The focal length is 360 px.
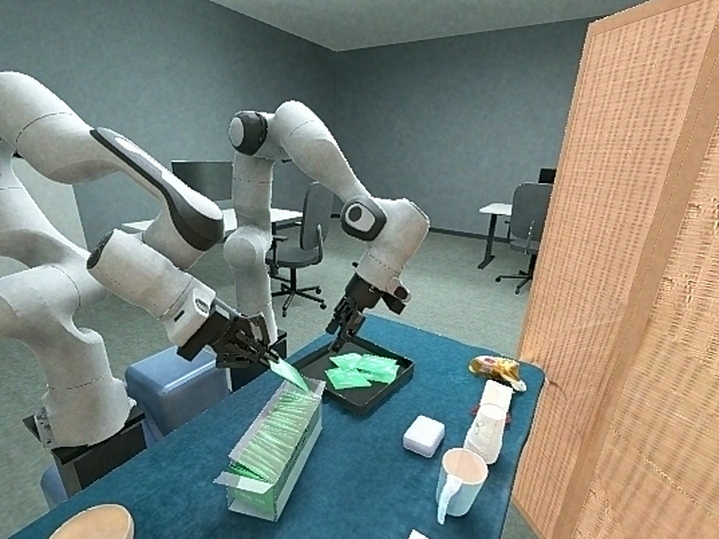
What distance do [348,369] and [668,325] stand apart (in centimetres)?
81.6

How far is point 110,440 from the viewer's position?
77.4 centimetres

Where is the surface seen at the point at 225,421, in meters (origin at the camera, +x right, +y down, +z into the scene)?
(-0.324, 0.370, 0.840)

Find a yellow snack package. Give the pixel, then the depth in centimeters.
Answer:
(477, 364), 106.3 centimeters

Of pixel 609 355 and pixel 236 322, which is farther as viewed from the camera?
pixel 609 355

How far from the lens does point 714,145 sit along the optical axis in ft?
2.520

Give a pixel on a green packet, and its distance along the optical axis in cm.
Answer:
[348,380], 100.0 cm

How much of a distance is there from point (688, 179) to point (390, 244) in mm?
689

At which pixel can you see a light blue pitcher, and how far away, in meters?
(453, 479), 0.596 meters

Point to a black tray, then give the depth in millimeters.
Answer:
(309,368), 1062 millimeters

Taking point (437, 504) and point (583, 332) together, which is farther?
point (583, 332)

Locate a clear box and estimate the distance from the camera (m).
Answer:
(285,423), 0.698 m

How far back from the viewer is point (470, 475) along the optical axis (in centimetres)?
66.4

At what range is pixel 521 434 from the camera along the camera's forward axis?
33.12 inches

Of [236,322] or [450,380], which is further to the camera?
[450,380]

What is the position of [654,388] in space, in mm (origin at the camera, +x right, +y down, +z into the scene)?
(755, 308, 912)

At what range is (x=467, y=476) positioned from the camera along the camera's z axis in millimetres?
668

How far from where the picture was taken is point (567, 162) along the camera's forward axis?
110.9cm

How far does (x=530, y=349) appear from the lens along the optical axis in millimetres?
1280

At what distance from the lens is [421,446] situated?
2.494 feet

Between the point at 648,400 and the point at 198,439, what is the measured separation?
1.127 metres

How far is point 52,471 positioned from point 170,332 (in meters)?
1.028
